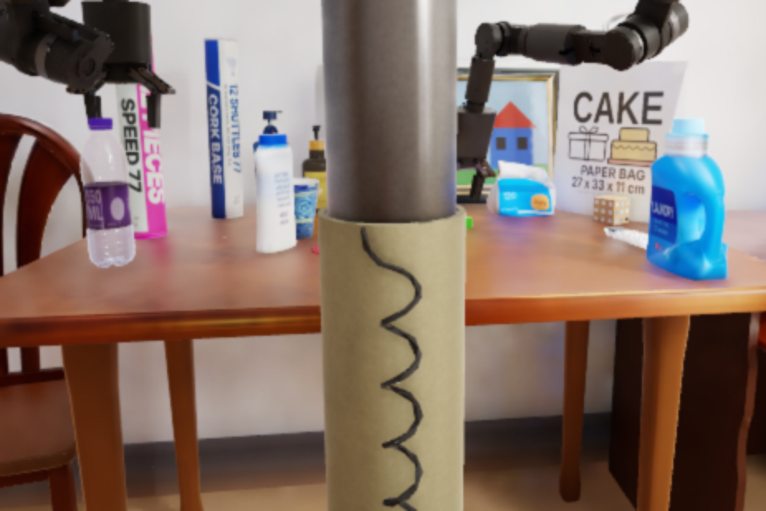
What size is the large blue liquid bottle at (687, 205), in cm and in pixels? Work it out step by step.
Actual size ≈ 21.9 cm
Opposite edges: (687, 134), (687, 279)
Size in the image = 279 − 134 = 145 px
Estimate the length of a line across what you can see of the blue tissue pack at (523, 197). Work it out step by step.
Actual size ≈ 15.6 cm
Opposite edges: (488, 197), (555, 197)
Size in the image = 555 − 488 = 67 px
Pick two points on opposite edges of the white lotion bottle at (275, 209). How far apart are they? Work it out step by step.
Actual size ≈ 20.3 cm
Opposite edges: (274, 134), (276, 251)
Size in the image = √((276 − 274)² + (251 − 134)²) = 117 px
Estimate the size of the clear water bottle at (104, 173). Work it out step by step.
Actual size ≈ 21.6 cm
Opposite edges: (100, 125), (113, 264)
Size in the image = √((113 − 100)² + (264 − 125)²) = 140 px
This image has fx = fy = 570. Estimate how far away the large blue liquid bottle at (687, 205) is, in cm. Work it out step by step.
Depth = focal length × actual size / size in the image = 570 × 21.9 / 145 = 86.1 cm
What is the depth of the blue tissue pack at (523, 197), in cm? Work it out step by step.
Depth = focal length × actual size / size in the image = 570 × 15.6 / 67 = 132.7 cm
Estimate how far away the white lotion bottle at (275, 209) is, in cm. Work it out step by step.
Depth = focal length × actual size / size in the image = 570 × 20.3 / 117 = 98.9 cm
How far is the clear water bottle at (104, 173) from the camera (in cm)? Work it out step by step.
Depth = focal length × actual size / size in the image = 570 × 21.6 / 140 = 87.9 cm
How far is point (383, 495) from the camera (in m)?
0.574
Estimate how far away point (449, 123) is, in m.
0.560
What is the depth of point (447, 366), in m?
0.580
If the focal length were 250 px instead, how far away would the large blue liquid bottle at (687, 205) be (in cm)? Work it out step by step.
Depth = focal length × actual size / size in the image = 250 × 21.9 / 145 = 37.8 cm
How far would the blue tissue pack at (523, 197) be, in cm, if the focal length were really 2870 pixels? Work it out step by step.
Depth = focal length × actual size / size in the image = 2870 × 15.6 / 67 = 668.2 cm
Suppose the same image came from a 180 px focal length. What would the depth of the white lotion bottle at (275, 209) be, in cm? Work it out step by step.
Depth = focal length × actual size / size in the image = 180 × 20.3 / 117 = 31.2 cm
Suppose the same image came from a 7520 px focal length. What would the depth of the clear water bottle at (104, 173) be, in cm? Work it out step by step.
Depth = focal length × actual size / size in the image = 7520 × 21.6 / 140 = 1160.2 cm
